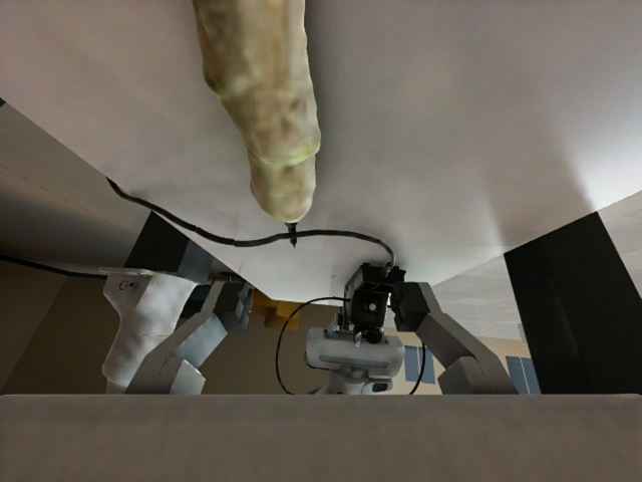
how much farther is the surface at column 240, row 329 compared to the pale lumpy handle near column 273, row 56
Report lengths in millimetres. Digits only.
35

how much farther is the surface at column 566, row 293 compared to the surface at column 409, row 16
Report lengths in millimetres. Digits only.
126

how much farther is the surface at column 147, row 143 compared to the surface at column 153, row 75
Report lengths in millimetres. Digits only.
40

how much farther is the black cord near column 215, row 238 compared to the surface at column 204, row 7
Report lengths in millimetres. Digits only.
109

